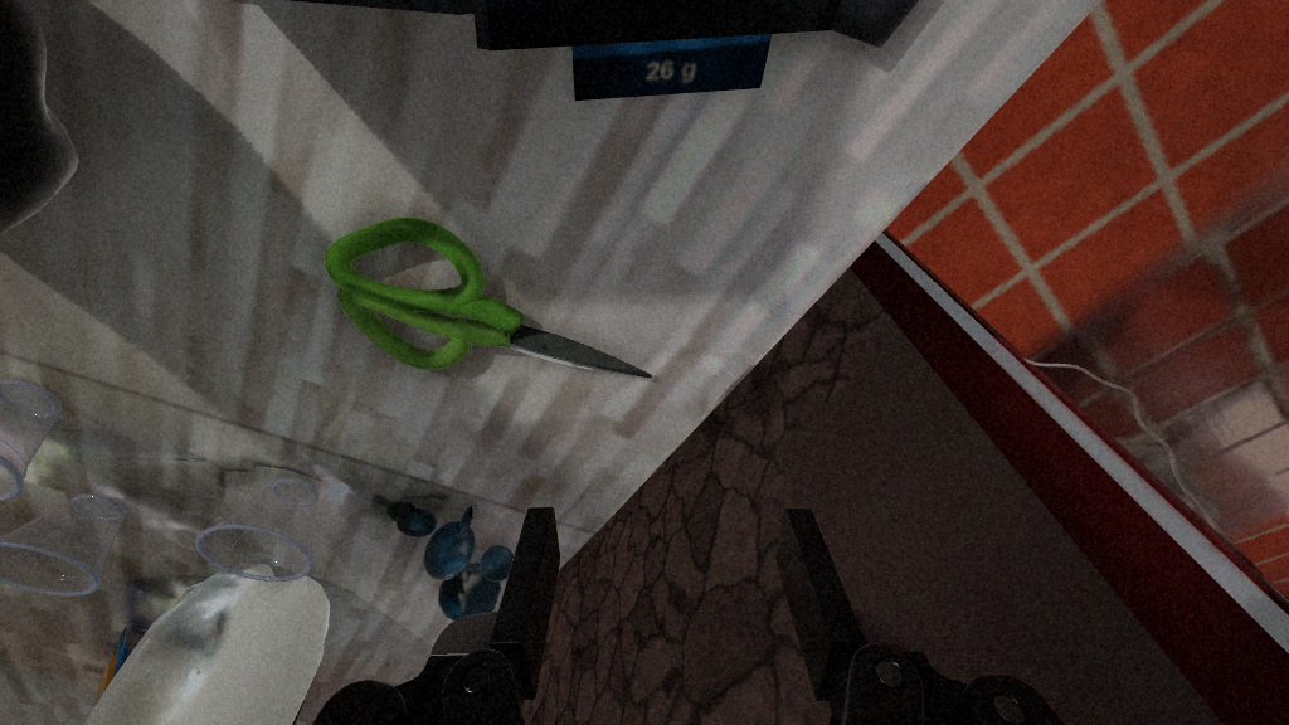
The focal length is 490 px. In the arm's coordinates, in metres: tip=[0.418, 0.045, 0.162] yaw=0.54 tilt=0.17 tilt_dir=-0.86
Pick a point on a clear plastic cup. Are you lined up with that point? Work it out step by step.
Clear plastic cup: at (34, 564)
Spot straight below the gripper: (653, 325)
Offset right in the image ≈ -0.336 m
Offset up in the image ≈ -0.129 m
Image right, in the arm's axes = (cos(yaw), sin(yaw)) = (cos(0.54), sin(0.54)) = (0.858, 0.514)
Image up, in the arm's axes = (-sin(yaw), cos(yaw)) = (-0.514, 0.858)
Move = offset right × image right + offset up × image up = -0.336 × (0.858, 0.514) + (-0.129) × (-0.514, 0.858) = (-0.222, -0.283) m
Goal = tip + move = (0.418, 0.045) + (-0.222, -0.283) = (0.196, -0.238) m
Length of the move = √((-0.222)² + (-0.283)²) = 0.360 m
Lined up (within 0.02 m)? 0.360 ≥ 0.02, so no
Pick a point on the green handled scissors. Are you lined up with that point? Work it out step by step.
Green handled scissors: at (418, 306)
Spot straight below the gripper: (653, 325)
Offset right in the image ≈ -0.094 m
Offset up in the image ≈ 0.018 m
Image right, in the arm's axes = (cos(yaw), sin(yaw)) = (cos(0.54), sin(0.54)) = (0.858, 0.514)
Image up, in the arm's axes = (-sin(yaw), cos(yaw)) = (-0.514, 0.858)
Move = offset right × image right + offset up × image up = -0.094 × (0.858, 0.514) + 0.018 × (-0.514, 0.858) = (-0.090, -0.033) m
Goal = tip + move = (0.418, 0.045) + (-0.090, -0.033) = (0.328, 0.012) m
Length of the move = √((-0.090)² + (-0.033)²) = 0.096 m
Lined up (within 0.02 m)? 0.096 ≥ 0.02, so no
